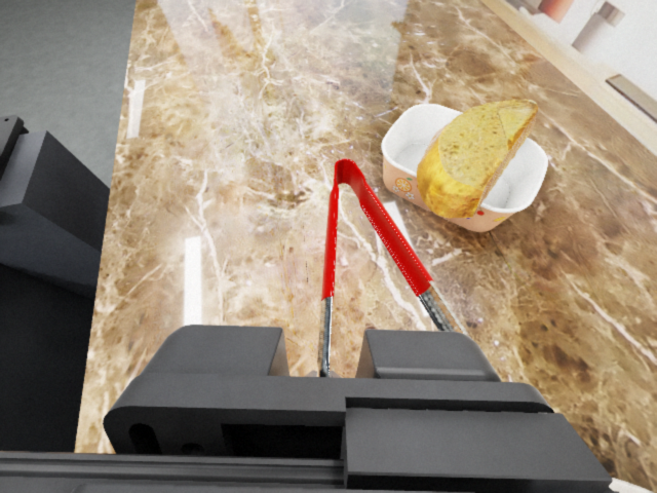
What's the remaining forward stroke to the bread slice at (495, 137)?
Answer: 19.2 centimeters
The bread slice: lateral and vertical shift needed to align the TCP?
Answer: 16.7 centimeters right / 10.8 centimeters up
